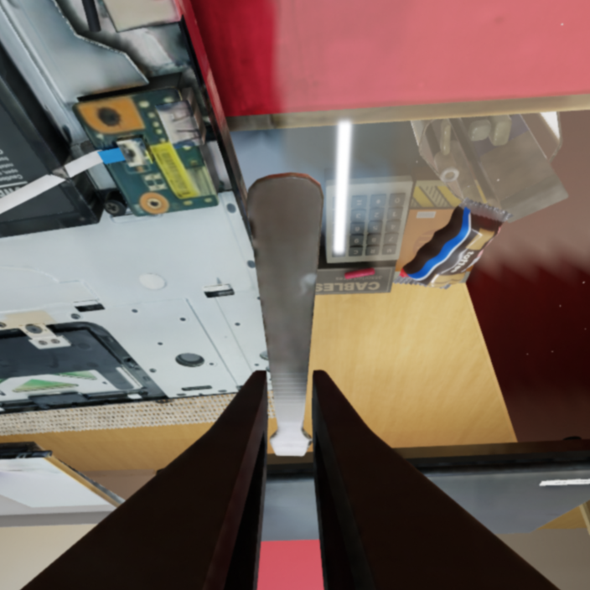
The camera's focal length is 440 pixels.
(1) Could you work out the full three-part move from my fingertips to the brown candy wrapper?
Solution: About 62 mm to the right, 22 mm up and 57 mm forward.
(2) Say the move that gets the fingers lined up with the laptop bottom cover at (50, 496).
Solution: Jog 241 mm to the left and 322 mm down.
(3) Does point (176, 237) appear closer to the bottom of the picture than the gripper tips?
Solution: No.
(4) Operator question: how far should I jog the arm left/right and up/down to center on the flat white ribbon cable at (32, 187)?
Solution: Shift 70 mm to the left and 42 mm up.
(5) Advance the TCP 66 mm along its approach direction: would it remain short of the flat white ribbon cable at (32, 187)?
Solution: no
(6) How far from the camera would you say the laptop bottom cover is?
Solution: I'd say 449 mm.
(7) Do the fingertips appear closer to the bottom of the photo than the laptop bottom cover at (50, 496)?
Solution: No.
